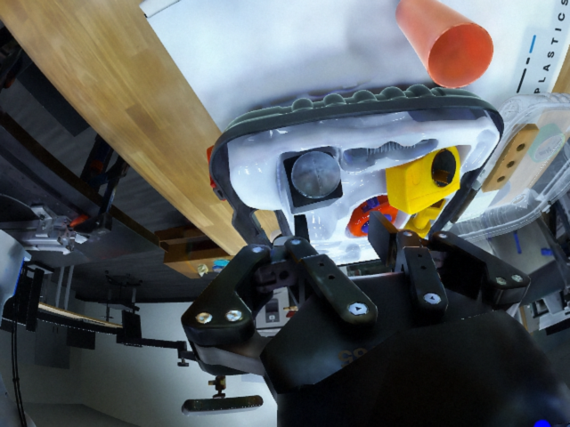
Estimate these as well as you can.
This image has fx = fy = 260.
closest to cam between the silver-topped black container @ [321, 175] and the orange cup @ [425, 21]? orange cup
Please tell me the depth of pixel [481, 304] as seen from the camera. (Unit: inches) 3
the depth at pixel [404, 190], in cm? 17
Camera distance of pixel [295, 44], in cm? 14
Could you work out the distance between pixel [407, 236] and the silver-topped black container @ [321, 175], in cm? 6
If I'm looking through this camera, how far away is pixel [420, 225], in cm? 26
